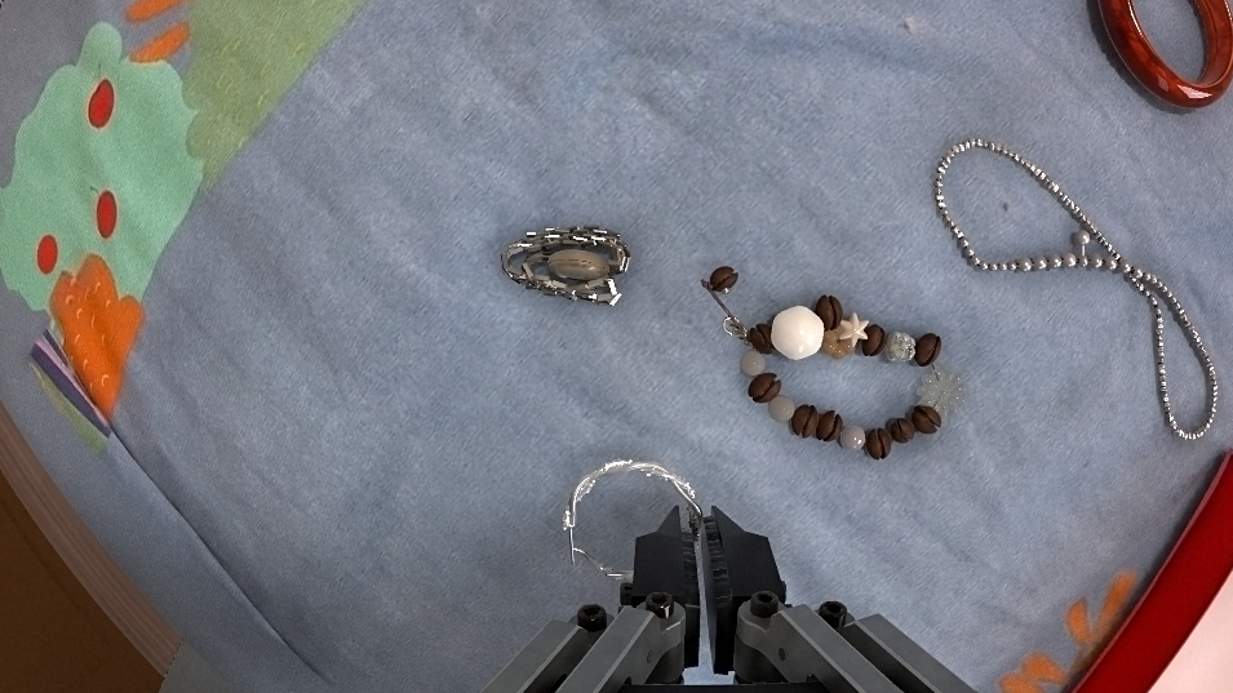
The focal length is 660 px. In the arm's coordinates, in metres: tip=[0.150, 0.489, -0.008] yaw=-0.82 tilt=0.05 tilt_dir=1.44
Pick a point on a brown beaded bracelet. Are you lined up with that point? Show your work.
Brown beaded bracelet: pixel (939, 400)
Where the gripper would land: (692, 467)
Offset right in the image ≈ 0.089 m
Offset up in the image ≈ 0.024 m
Image right, in the arm's axes = (cos(yaw), sin(yaw)) = (cos(-0.82), sin(-0.82)) = (0.682, -0.731)
Image up, in the arm's axes = (-sin(yaw), cos(yaw)) = (0.731, 0.682)
Move = offset right × image right + offset up × image up = 0.089 × (0.682, -0.731) + 0.024 × (0.731, 0.682) = (0.078, -0.049) m
Target = tip + move = (0.150, 0.489) + (0.078, -0.049) = (0.228, 0.440) m
Distance to move = √(0.078² + (-0.049)²) = 0.092 m
Lined up (within 0.02 m)? 0.092 ≥ 0.02, so no
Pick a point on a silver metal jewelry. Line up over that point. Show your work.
Silver metal jewelry: pixel (595, 274)
Where the gripper would land: (692, 467)
Offset right in the image ≈ -0.032 m
Offset up in the image ≈ 0.067 m
Image right, in the arm's axes = (cos(yaw), sin(yaw)) = (cos(-0.82), sin(-0.82)) = (0.682, -0.731)
Image up, in the arm's axes = (-sin(yaw), cos(yaw)) = (0.731, 0.682)
Move = offset right × image right + offset up × image up = -0.032 × (0.682, -0.731) + 0.067 × (0.731, 0.682) = (0.027, 0.069) m
Target = tip + move = (0.150, 0.489) + (0.027, 0.069) = (0.177, 0.558) m
Distance to move = √(0.027² + 0.069²) = 0.074 m
Already lined up (within 0.02 m)? 0.074 ≥ 0.02, so no
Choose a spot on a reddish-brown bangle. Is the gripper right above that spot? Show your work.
Reddish-brown bangle: pixel (1138, 52)
Where the gripper would land: (692, 467)
Offset right in the image ≈ 0.165 m
Offset up in the image ≈ 0.158 m
Image right, in the arm's axes = (cos(yaw), sin(yaw)) = (cos(-0.82), sin(-0.82)) = (0.682, -0.731)
Image up, in the arm's axes = (-sin(yaw), cos(yaw)) = (0.731, 0.682)
Move = offset right × image right + offset up × image up = 0.165 × (0.682, -0.731) + 0.158 × (0.731, 0.682) = (0.228, -0.013) m
Target = tip + move = (0.150, 0.489) + (0.228, -0.013) = (0.378, 0.476) m
Distance to move = √(0.228² + (-0.013)²) = 0.228 m
Lined up (within 0.02 m)? 0.228 ≥ 0.02, so no
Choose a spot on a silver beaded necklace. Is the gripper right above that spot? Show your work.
Silver beaded necklace: pixel (1056, 262)
Where the gripper would land: (692, 467)
Offset right in the image ≈ 0.130 m
Offset up in the image ≈ 0.075 m
Image right, in the arm's axes = (cos(yaw), sin(yaw)) = (cos(-0.82), sin(-0.82)) = (0.682, -0.731)
Image up, in the arm's axes = (-sin(yaw), cos(yaw)) = (0.731, 0.682)
Move = offset right × image right + offset up × image up = 0.130 × (0.682, -0.731) + 0.075 × (0.731, 0.682) = (0.143, -0.044) m
Target = tip + move = (0.150, 0.489) + (0.143, -0.044) = (0.293, 0.445) m
Distance to move = √(0.143² + (-0.044)²) = 0.150 m
Lined up (within 0.02 m)? 0.150 ≥ 0.02, so no
